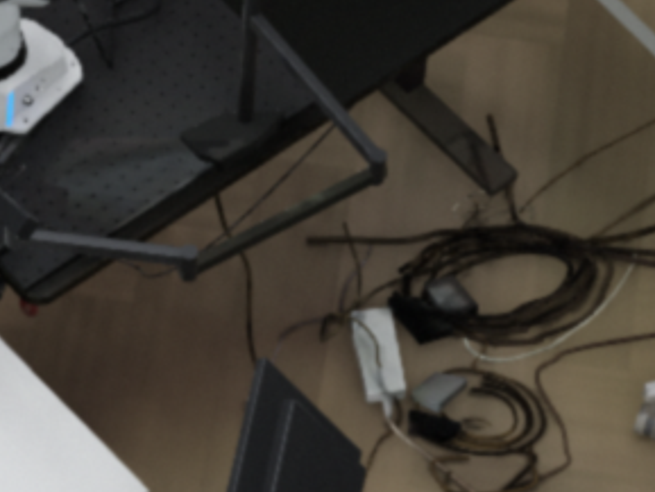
* **the white socket strip located at (x=377, y=384) range from camera:** 5.30 meters
* **the spot at pixel (x=332, y=57) z distance from camera:** 4.80 meters
* **the spot at pixel (x=617, y=309) depth:** 5.46 meters
* **distance between the white socket strip located at (x=377, y=384) and the spot at pixel (x=171, y=259):** 1.15 meters
* **sensor-to-spot at pixel (x=497, y=427) distance:** 5.30 meters
* **Distance (the spot at pixel (x=413, y=73), the spot at pixel (x=332, y=57)):** 0.84 meters
